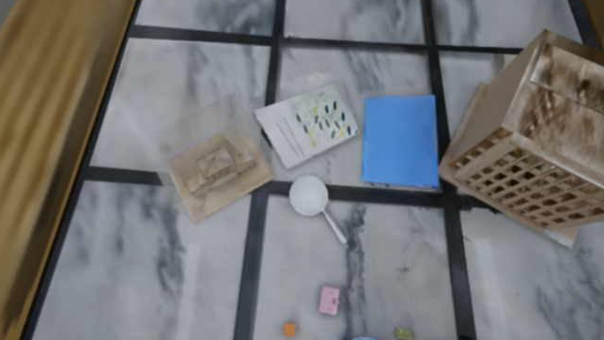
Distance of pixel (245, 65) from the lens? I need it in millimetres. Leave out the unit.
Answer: 1123
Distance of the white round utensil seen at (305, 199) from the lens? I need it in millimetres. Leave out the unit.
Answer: 958
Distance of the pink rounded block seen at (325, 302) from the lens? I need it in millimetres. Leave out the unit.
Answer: 846
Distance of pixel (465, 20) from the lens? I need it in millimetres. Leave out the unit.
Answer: 1245
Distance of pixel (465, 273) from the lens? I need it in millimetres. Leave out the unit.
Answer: 916
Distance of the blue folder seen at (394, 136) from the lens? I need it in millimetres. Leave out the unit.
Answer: 1038
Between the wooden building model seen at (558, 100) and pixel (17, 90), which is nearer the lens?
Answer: wooden building model seen at (558, 100)
